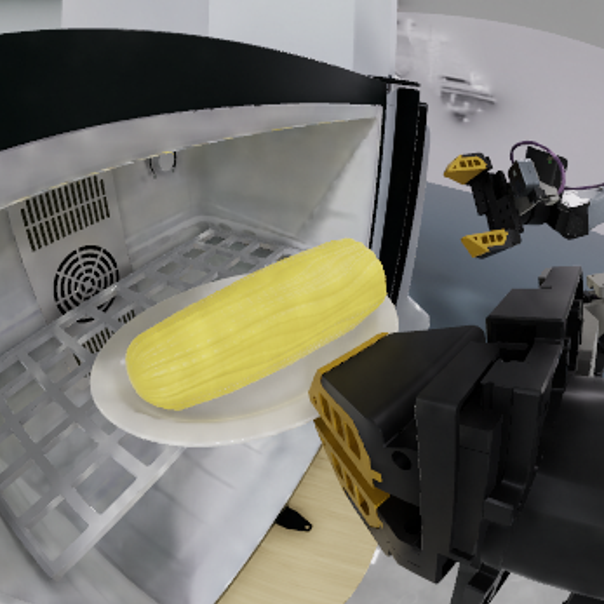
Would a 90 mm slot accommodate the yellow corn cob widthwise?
Yes.
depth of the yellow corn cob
Roughly 150 mm.
